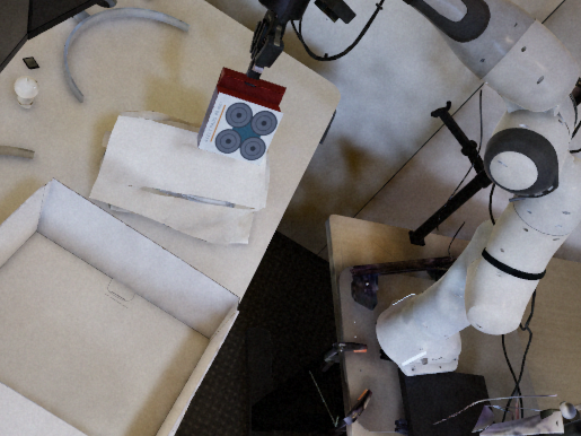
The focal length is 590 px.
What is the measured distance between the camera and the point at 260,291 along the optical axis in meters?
2.339

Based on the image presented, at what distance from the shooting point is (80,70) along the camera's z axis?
132.6 centimetres

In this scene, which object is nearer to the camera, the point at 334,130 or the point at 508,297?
the point at 508,297

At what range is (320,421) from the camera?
79.71 inches

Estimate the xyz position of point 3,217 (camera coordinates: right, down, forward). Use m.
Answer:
(-0.523, -0.001, 1.066)

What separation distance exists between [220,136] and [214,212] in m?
0.218

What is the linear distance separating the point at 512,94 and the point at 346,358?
735 millimetres

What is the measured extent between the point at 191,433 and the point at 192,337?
0.979 m

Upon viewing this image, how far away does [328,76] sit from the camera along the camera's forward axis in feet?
6.305

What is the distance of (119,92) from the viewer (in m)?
1.342

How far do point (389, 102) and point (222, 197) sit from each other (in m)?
0.921

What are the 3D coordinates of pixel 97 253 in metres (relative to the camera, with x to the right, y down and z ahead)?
(-0.350, 0.064, 1.065)

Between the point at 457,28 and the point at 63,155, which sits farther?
the point at 63,155

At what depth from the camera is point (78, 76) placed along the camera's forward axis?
1315 mm

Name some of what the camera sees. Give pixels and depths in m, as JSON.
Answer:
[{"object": "cloth", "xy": [134, 153], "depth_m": 1.120}]

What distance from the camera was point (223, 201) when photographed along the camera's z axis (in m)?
1.224

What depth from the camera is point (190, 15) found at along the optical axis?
5.220 feet

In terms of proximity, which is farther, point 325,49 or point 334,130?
point 334,130
